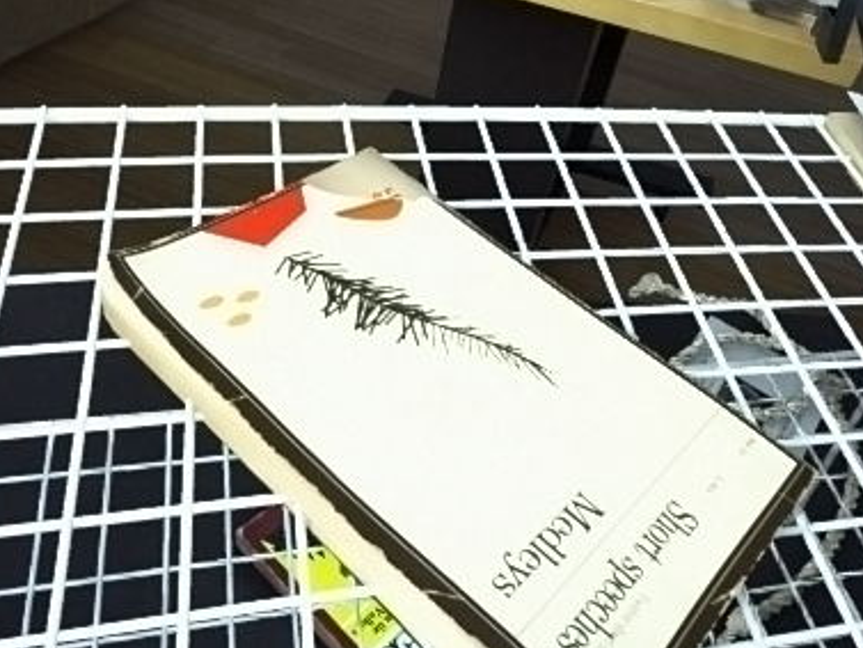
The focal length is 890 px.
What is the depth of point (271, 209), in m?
0.282
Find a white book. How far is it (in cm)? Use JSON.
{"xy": [598, 550], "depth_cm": 21.3}
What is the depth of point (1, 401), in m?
0.642
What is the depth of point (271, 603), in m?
0.204
